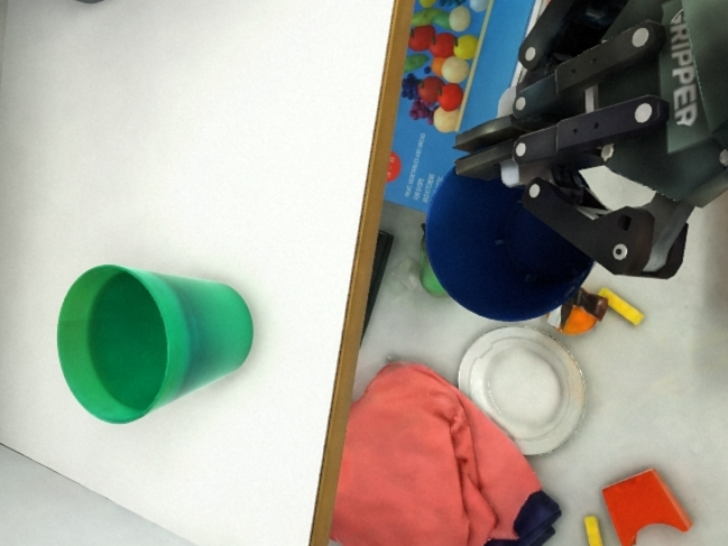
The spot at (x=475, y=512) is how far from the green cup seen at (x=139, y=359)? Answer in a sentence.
The estimated distance from the spot at (x=475, y=512) to the green cup seen at (x=139, y=359) is 57.6 cm.

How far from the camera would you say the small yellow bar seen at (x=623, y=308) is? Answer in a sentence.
Looking through the camera, the small yellow bar seen at (x=623, y=308) is about 78.4 cm away.

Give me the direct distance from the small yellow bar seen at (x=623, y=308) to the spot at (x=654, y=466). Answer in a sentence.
Taking depth into account, the small yellow bar seen at (x=623, y=308) and the spot at (x=654, y=466) are 17.8 cm apart.

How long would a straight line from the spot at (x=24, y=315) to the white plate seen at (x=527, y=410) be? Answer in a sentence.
The actual distance between the spot at (x=24, y=315) and the white plate seen at (x=527, y=410) is close to 57.6 cm.

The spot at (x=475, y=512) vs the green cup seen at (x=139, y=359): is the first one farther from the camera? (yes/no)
Yes.

